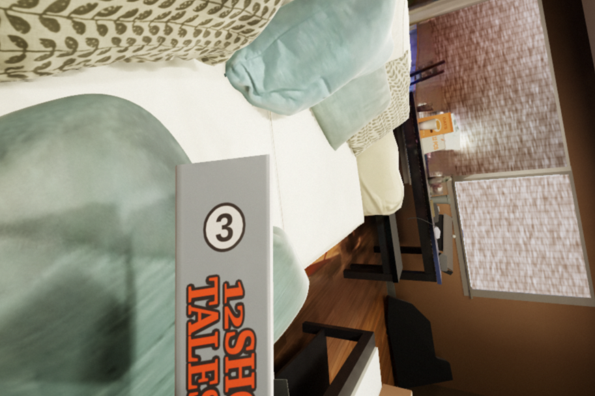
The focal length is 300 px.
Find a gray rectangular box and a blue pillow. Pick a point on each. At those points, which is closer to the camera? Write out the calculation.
Gray rectangular box: pixel (241, 195), depth ≈ 7.6 cm
Blue pillow: pixel (318, 55), depth ≈ 66.0 cm
Compare the depths: 7.6 < 66.0
Closer: gray rectangular box
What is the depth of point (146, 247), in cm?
20.7
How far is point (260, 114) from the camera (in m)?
0.774
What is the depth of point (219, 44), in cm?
44.8
